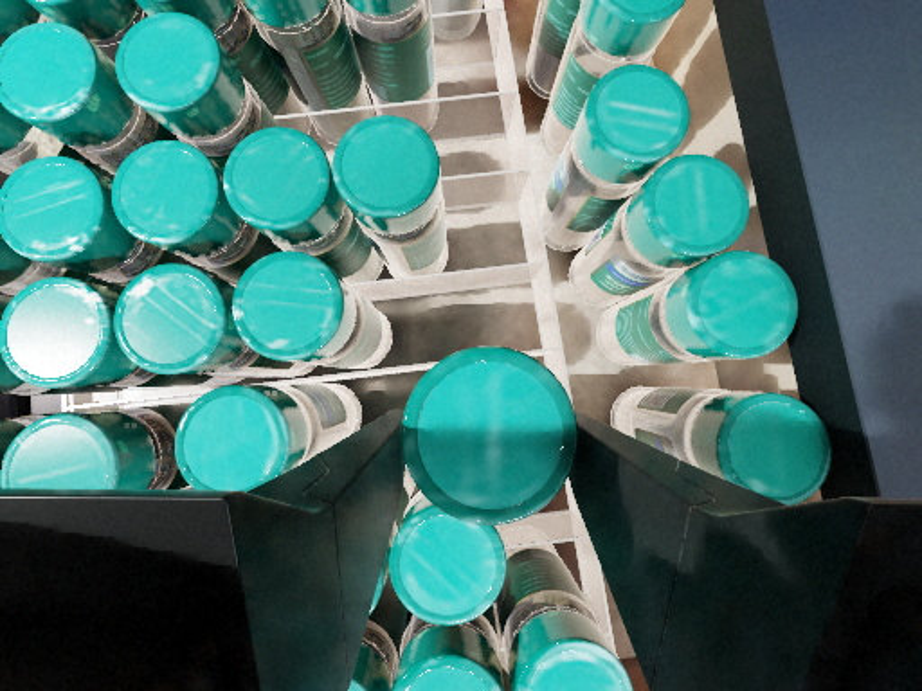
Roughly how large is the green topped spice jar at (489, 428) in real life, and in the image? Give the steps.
Physical size ≈ 4.1 cm
Opposite edges: (489, 345), (489, 524)
Size in the image = 524 - 345 = 179 px
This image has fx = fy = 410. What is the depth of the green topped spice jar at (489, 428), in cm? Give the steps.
Depth = focal length × physical size / size in the image = 410 × 4.1 / 179 = 9.4 cm
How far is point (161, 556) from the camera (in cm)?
3.7
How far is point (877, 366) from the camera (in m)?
0.138
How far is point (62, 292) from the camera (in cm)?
15.2
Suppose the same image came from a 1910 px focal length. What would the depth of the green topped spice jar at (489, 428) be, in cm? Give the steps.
Depth = focal length × physical size / size in the image = 1910 × 4.1 / 179 = 43.7 cm
